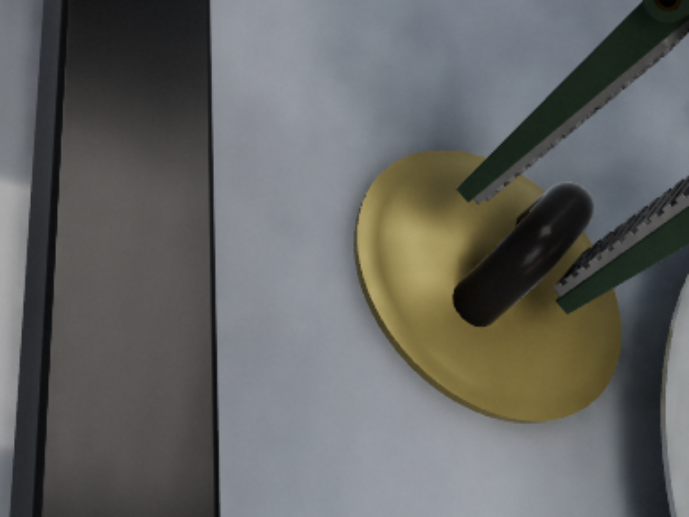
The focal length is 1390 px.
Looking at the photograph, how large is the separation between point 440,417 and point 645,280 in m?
0.098

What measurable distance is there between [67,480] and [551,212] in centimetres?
14.8

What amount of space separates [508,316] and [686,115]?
14.0 centimetres

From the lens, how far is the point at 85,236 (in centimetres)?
30.6

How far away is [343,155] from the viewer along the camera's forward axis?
1.269ft

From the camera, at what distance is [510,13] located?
1.496 ft

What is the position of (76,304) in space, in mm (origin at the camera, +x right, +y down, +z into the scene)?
(-58, 10, 296)

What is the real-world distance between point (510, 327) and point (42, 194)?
129 millimetres

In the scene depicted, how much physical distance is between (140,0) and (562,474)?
16.3 centimetres

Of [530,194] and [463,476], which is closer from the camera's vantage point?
[463,476]

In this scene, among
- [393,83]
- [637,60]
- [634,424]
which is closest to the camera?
[637,60]

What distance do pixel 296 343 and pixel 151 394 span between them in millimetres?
60

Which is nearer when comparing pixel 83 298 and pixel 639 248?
pixel 83 298

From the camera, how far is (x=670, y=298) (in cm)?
42.1

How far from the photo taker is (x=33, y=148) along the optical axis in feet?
1.106

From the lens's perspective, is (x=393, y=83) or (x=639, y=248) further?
(x=393, y=83)

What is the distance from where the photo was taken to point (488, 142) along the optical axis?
41.8cm

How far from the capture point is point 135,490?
0.919 feet

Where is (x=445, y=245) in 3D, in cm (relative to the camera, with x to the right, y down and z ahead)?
(2.7, -0.4, 37.3)

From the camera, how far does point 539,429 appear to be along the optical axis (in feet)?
1.210

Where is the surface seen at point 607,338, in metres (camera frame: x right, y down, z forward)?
(0.073, 0.022, 0.393)

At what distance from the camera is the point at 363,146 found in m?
0.392

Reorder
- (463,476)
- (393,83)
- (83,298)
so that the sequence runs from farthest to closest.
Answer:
(393,83)
(463,476)
(83,298)
